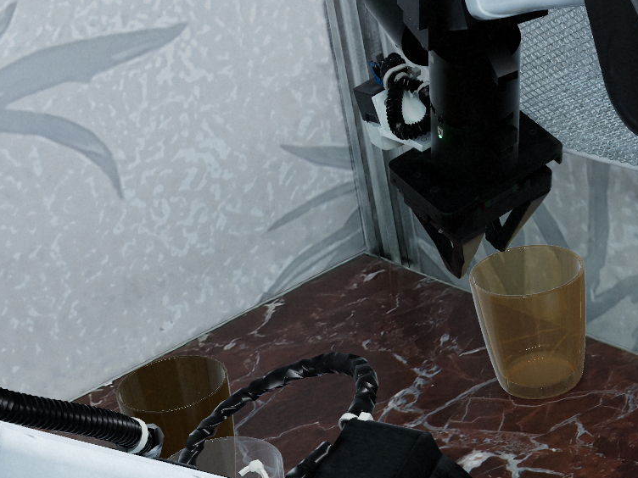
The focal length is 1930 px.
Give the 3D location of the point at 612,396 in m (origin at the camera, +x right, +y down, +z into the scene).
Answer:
(0.213, 0.114, 1.396)

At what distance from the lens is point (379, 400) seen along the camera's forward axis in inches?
56.95

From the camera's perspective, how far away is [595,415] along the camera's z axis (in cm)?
137.5

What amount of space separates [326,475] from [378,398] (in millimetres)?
607

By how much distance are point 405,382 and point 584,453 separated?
0.182m

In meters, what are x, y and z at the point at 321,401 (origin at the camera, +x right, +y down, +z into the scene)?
(0.002, 0.123, 1.460)

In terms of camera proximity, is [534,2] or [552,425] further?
[552,425]

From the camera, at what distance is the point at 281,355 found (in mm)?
1537

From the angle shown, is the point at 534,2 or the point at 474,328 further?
the point at 474,328

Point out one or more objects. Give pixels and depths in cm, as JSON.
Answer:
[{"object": "amber short glass", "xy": [523, 310], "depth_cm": 136.3}]

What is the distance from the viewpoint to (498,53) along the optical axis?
1.184 meters

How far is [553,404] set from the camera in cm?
139.9

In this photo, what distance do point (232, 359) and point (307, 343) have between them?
0.062 m

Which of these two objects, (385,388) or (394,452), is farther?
(385,388)

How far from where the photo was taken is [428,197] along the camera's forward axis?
1.262m

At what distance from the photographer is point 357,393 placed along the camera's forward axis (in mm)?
887

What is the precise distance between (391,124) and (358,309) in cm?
32.0

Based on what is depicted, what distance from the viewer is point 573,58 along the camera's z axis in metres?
1.440
